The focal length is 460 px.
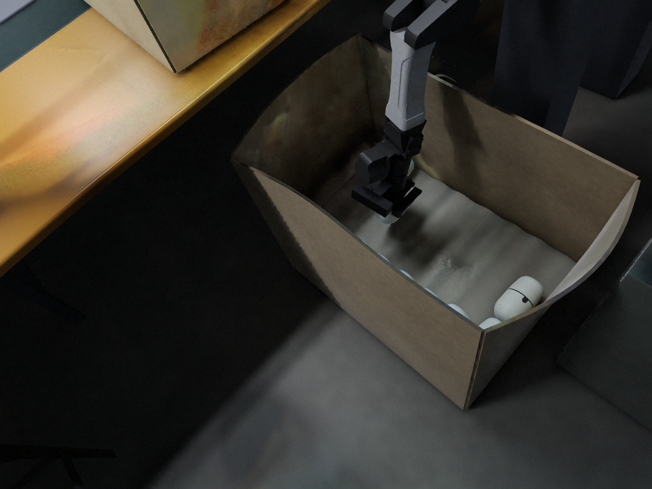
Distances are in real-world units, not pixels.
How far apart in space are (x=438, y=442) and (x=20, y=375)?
4.009ft

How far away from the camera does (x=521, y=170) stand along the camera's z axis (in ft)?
3.304

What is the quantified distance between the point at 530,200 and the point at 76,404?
4.343 ft

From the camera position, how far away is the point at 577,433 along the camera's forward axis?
3.410 feet

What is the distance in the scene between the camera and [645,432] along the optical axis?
1015mm

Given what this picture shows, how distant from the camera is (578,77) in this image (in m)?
1.038

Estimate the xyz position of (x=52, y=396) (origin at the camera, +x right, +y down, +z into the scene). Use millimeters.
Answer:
(-789, 438, 1340)

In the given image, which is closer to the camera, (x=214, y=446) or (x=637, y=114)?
(x=214, y=446)

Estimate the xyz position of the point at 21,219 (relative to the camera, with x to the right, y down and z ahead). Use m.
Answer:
(-0.482, -0.039, 0.736)

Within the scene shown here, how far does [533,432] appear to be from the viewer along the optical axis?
105.7 centimetres

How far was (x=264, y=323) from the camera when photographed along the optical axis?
1.320m

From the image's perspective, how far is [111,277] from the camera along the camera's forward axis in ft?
4.944

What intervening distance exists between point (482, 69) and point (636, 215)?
2.348ft

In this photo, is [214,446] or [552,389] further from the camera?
[214,446]

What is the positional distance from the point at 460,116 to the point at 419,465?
2.584 feet

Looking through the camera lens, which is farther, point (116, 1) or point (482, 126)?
point (482, 126)

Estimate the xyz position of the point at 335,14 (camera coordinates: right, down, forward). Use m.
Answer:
(0.041, -0.963, 1.944)

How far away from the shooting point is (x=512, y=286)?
104.3 centimetres

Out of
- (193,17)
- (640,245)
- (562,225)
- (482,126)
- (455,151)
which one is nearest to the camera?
(193,17)

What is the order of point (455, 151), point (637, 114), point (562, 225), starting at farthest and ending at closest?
1. point (637, 114)
2. point (455, 151)
3. point (562, 225)

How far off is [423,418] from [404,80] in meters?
0.774

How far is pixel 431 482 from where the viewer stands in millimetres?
1049

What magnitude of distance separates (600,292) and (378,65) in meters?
0.792
